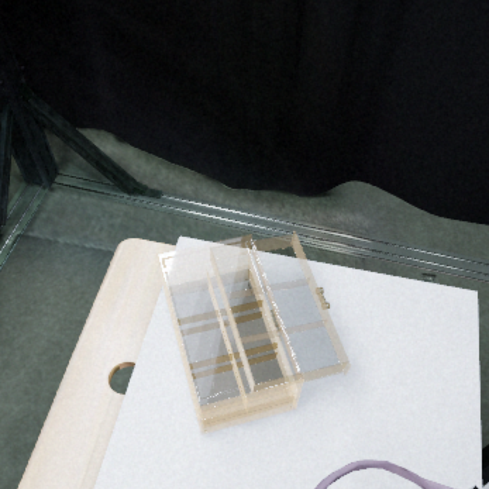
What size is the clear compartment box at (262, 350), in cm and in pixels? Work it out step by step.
Actual size ≈ 24.9 cm
Edges: (234, 238), (279, 414)
Apparent size = sqrt((279 - 234)^2 + (414 - 238)^2) = 182 px
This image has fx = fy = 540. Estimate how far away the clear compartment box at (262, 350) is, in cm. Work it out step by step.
Depth = focal length * actual size / apparent size = 540 * 24.9 / 182 = 73.9 cm
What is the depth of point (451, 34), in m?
1.356
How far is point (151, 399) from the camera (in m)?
0.733
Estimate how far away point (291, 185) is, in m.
1.727
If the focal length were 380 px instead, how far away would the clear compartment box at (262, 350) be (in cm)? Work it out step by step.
Depth = focal length * actual size / apparent size = 380 * 24.9 / 182 = 52.0 cm
